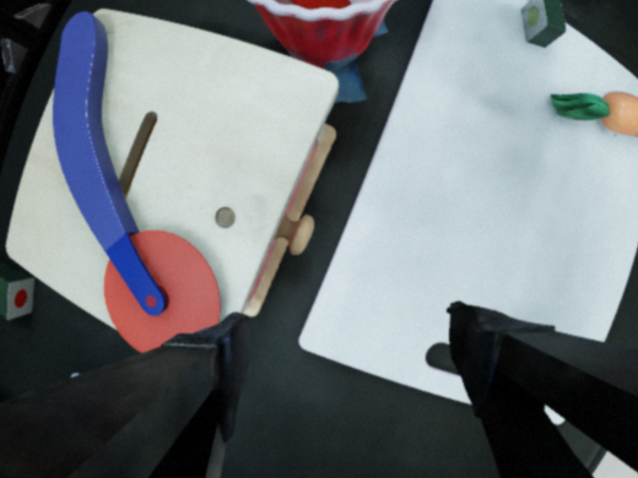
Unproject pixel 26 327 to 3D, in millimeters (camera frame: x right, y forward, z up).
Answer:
(-297, 263, -89)

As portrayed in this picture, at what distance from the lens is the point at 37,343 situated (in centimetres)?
26.4

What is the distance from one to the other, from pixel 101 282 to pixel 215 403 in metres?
0.121

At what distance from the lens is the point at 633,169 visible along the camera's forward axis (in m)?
0.238

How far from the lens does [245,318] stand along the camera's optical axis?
0.085 m

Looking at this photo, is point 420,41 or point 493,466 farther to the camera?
point 493,466

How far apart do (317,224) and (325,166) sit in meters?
0.043

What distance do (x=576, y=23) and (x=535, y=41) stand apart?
3.33 inches

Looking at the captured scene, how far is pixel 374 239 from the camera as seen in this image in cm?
24.6

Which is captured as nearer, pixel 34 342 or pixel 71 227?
pixel 71 227

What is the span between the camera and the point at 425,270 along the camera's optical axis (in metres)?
0.247

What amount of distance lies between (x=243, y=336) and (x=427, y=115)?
0.716ft

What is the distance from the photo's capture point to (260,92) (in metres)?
0.141

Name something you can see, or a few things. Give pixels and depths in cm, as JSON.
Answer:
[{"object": "wooden box", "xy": [231, 194], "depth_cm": 14.4}, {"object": "toy cutter", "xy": [160, 288], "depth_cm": 13.6}]

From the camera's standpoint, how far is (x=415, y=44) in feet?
0.794

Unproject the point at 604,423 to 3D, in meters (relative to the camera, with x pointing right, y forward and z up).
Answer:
(0.037, 0.031, -0.024)

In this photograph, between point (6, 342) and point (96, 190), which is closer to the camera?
point (96, 190)

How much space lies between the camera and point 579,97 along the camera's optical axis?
207 mm
